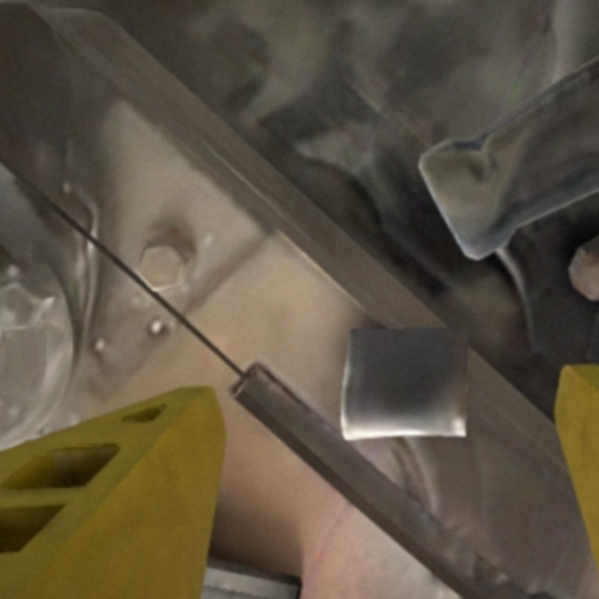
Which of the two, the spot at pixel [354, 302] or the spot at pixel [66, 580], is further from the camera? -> spot at pixel [354, 302]
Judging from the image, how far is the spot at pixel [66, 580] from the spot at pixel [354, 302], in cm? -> 10.2
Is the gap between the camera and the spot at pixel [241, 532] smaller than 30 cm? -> yes
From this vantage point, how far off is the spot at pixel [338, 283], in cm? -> 14.8
